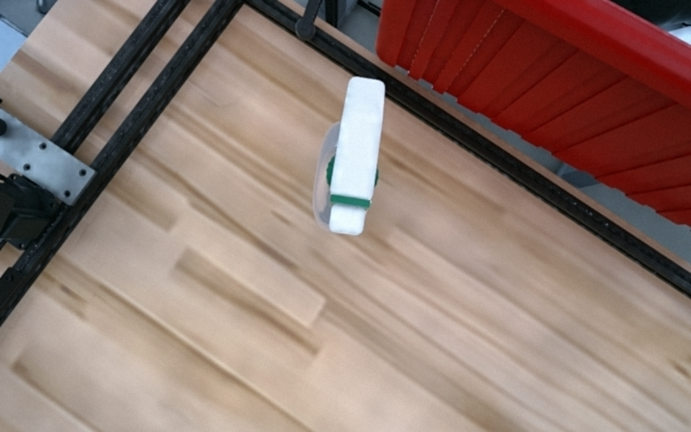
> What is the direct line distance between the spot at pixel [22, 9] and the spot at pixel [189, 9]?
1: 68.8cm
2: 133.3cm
2: 133.3cm
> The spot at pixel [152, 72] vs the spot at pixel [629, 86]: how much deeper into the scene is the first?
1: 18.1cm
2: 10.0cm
1: 18.1cm
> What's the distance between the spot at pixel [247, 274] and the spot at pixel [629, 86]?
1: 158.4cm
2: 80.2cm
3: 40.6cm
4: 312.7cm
3: 40.6cm
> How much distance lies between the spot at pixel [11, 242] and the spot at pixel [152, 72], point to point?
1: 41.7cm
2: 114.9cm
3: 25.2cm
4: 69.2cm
3: 25.2cm
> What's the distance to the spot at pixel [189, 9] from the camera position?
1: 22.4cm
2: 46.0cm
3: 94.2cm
2: 46.0cm
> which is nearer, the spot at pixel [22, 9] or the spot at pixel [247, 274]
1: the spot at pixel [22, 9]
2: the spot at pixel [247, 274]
2: the spot at pixel [247, 274]
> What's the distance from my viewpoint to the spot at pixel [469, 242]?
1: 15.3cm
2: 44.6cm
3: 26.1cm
2: 44.6cm
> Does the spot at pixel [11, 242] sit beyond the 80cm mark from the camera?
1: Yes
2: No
2: No
